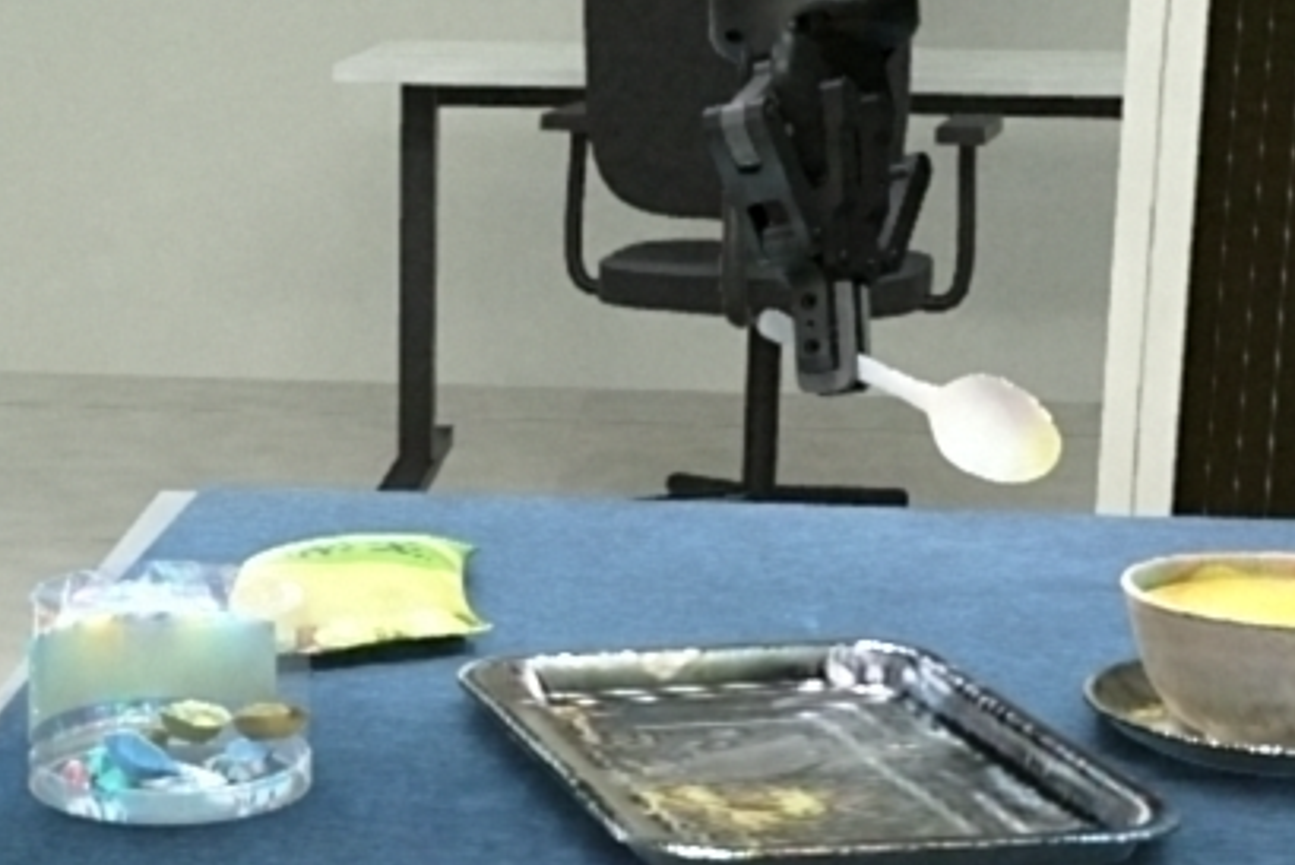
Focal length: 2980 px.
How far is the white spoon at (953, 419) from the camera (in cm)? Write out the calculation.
Real span ≈ 2.7 cm
Opposite edges: (943, 451), (968, 377)
Span in the image = √((968 - 943)² + (451 - 377)²) = 78 px
Distance = focal length · real span / span in the image = 2980 · 2.7 / 78 = 103.2 cm
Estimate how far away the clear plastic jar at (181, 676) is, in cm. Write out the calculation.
Real span ≈ 9.7 cm
Opposite edges: (29, 676), (309, 676)
Span in the image = 309 - 29 = 280 px
Distance = focal length · real span / span in the image = 2980 · 9.7 / 280 = 103.2 cm
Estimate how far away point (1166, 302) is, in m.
1.876
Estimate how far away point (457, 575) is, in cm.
129.4
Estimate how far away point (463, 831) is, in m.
1.012
